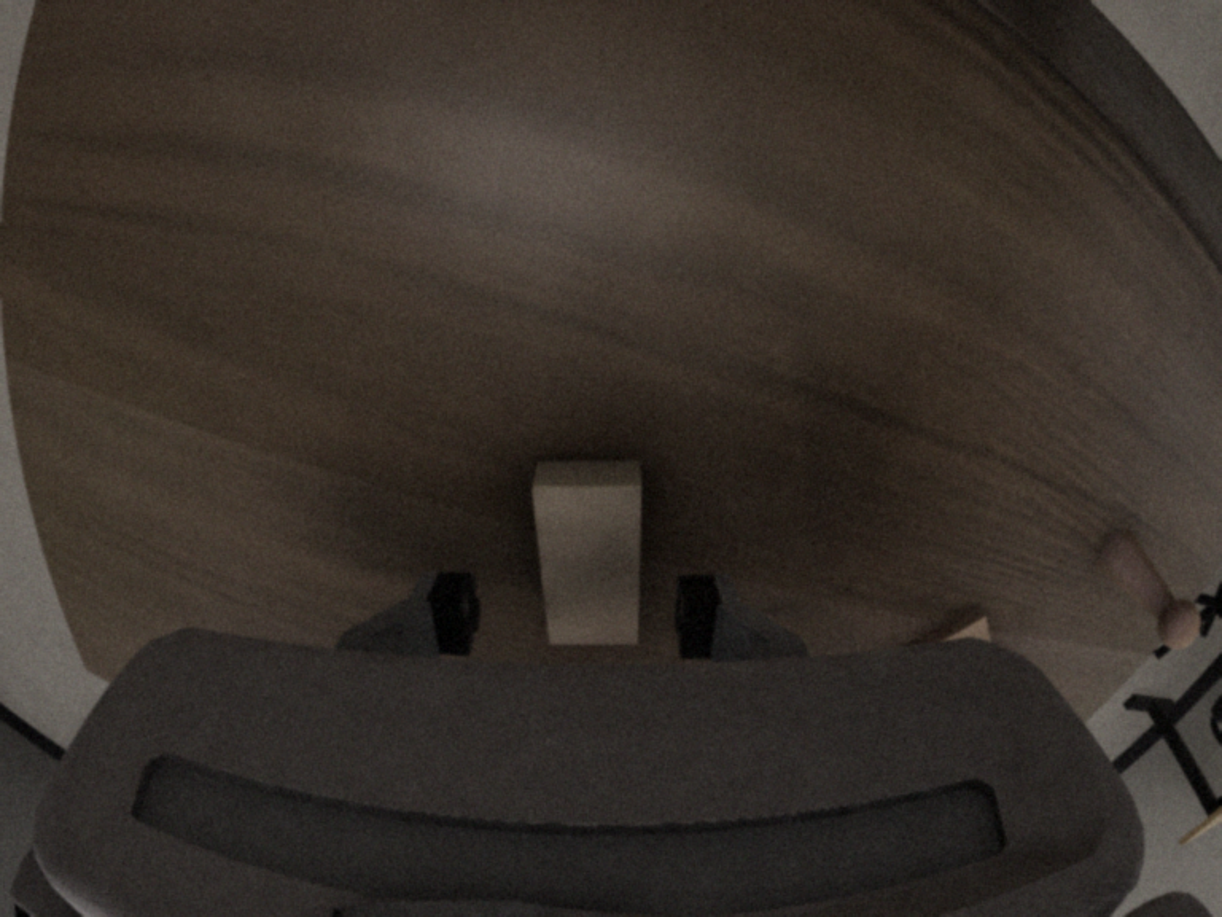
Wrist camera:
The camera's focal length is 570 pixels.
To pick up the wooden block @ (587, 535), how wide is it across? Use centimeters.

2.8

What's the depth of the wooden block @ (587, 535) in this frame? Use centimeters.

15.4

